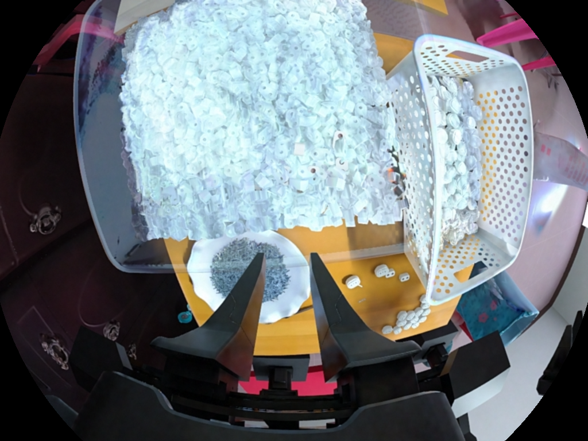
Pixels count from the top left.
Question: Tell me how far into the scene the surface at x=136, y=88 sits, measured from the camera. Use millimeters. Answer in a sentence.
Answer: The camera is 142 millimeters from the surface at x=136, y=88.

Question: Are the gripper fingertips closer than 200 millimeters to the white perforated basket @ x=501, y=247?
Answer: no

Question: What's the along-axis gap between the gripper tips and the surface at x=180, y=45? Use millimeters. Tell me briefly.
Answer: Around 120 millimeters forward.

Question: In the direction the gripper is pointing, how far off is the surface at x=489, y=119? Use millimeters. Tell me briefly.
Answer: 168 millimeters more.

Question: The surface at x=136, y=88 sits on which side of the fingers, left or right? Tell me briefly.
Answer: Hmm, left.

Question: Tell me whether the surface at x=489, y=119 is left or right of the end effector. Tell me briefly.
Answer: Right, judging by the image.

